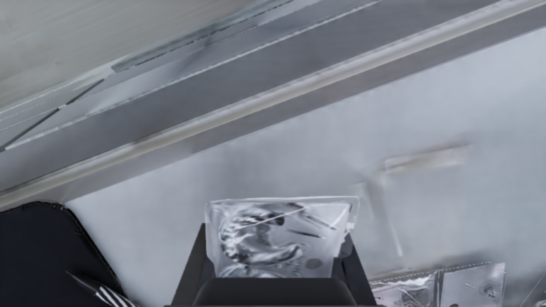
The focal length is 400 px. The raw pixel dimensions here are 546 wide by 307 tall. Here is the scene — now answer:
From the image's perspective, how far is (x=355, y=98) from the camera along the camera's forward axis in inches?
7.75

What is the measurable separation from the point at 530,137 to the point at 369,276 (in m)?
0.12

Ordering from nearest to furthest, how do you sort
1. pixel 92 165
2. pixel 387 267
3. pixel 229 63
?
pixel 387 267, pixel 92 165, pixel 229 63

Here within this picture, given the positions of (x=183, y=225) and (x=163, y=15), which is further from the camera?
(x=163, y=15)

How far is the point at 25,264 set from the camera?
23.2 cm

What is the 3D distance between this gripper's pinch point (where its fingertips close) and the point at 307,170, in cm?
7.1

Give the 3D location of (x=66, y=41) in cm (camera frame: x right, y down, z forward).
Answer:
(-65.6, -35.6, 128.4)

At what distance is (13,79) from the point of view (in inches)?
52.48

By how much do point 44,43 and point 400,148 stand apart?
54.45 inches

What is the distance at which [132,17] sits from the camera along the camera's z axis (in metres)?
1.25

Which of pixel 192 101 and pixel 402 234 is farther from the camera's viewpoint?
pixel 192 101

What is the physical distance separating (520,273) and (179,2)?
1.21 metres

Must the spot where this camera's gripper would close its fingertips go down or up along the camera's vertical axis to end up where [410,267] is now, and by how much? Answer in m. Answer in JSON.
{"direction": "down", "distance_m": 0.035}

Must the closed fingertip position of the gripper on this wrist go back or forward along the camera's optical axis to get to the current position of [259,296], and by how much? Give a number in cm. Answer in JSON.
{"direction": "back", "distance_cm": 9.2}

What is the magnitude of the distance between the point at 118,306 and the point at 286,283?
0.21 metres

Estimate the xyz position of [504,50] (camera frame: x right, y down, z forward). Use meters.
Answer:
(0.107, -0.048, 0.188)

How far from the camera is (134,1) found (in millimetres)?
1236

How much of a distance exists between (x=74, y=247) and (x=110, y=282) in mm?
30

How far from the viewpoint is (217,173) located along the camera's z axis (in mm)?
213

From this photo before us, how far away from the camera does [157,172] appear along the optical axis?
0.698 feet

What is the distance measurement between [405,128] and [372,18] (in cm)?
18.6

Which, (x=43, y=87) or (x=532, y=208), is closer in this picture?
(x=532, y=208)

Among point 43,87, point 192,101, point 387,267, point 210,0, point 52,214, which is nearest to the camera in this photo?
point 52,214

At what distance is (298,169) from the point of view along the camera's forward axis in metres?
0.21

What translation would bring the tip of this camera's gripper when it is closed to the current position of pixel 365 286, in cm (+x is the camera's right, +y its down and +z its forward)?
(2.6, 0.6, -3.1)

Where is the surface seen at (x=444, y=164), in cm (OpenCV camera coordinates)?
(9.0, 0.6, 21.2)

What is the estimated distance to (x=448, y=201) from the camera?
0.725ft
